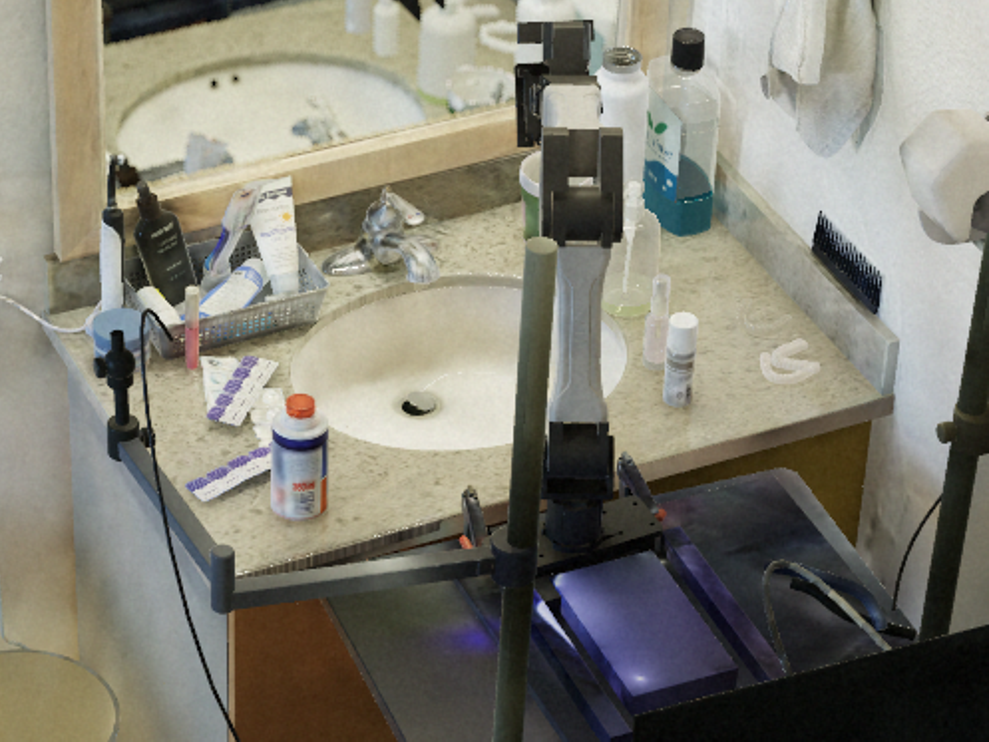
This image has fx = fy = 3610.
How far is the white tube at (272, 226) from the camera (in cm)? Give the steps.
True size ≈ 11.5 cm
Endpoints: (269, 183), (277, 274)
Size in the image = √((277 - 269)² + (274 - 183)²) = 91 px
Depth = focal length · true size / size in the image = 3610 · 11.5 / 91 = 456.2 cm
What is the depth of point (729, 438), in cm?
430.2
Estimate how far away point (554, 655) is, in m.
3.92
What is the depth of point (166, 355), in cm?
440.3
